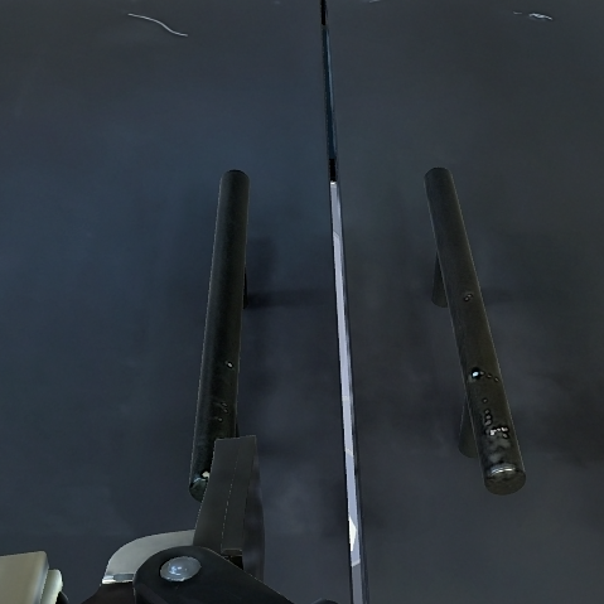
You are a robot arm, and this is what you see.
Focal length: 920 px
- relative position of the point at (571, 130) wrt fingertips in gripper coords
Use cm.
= 9.4 right; 1.9 up; 30.4 forward
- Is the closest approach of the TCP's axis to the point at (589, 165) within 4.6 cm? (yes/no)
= No
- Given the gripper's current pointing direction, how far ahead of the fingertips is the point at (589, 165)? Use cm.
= 27.3
